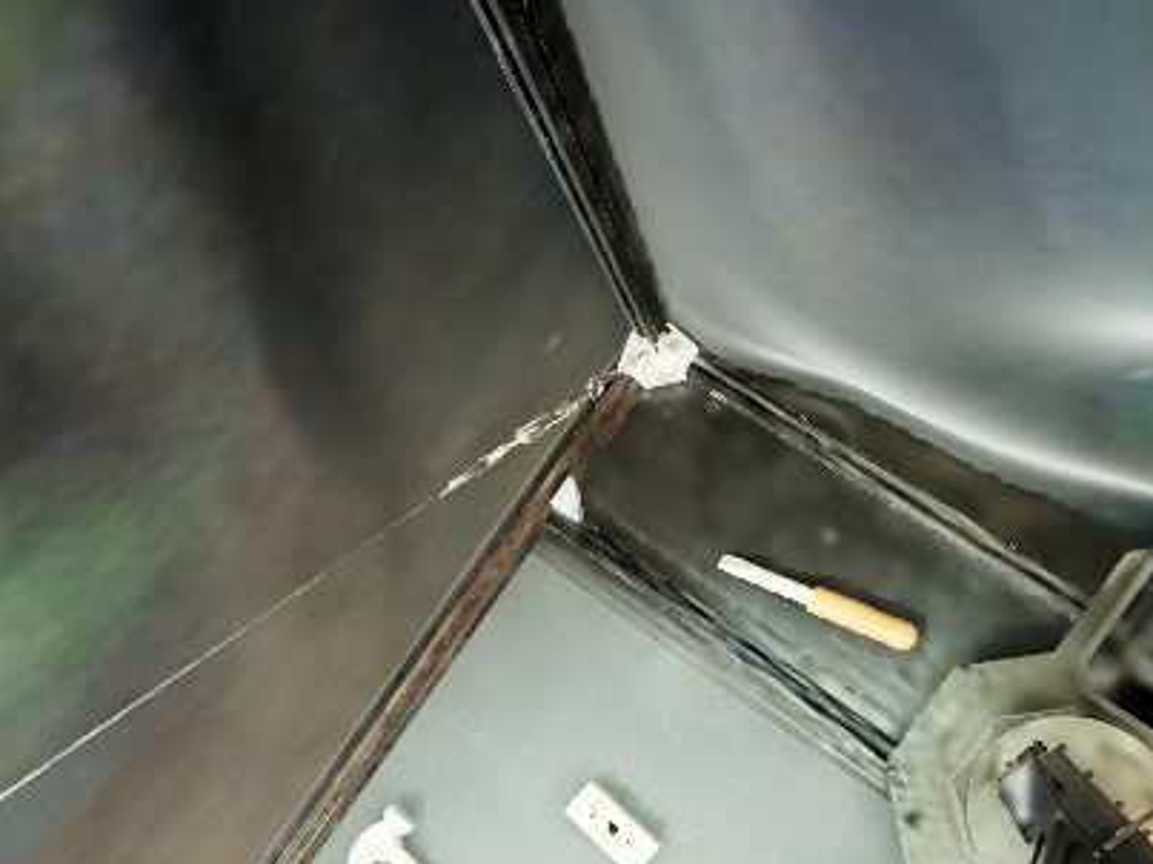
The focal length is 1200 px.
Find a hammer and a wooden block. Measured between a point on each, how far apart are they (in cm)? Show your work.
Hammer: at (384, 836), depth ≈ 98.4 cm
Wooden block: at (619, 848), depth ≈ 93.3 cm
Difference in the image plane ≈ 18.5 cm
Depth difference = 98.4 − 93.3 = 5.1 cm
Total distance = √(difference in the image plane² + depth difference²) = √(18.5² + 5.1²) = 19.2 cm
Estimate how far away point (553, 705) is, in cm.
98.5
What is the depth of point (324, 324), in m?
0.578
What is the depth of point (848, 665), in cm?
92.6
